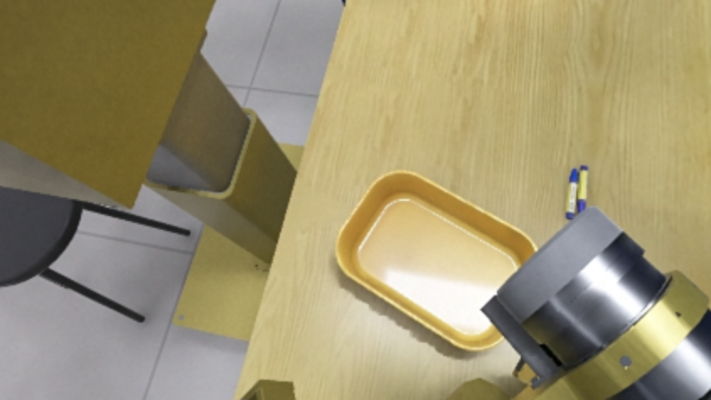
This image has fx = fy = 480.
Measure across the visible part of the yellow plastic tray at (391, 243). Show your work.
Physical span: about 16.4 cm
Opposite edges: (405, 313), (468, 200)
Apparent span = sqrt((468 - 405)^2 + (313 - 200)^2) = 129 px
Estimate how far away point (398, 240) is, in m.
0.679
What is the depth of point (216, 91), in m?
0.605
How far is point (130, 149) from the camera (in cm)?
44.3
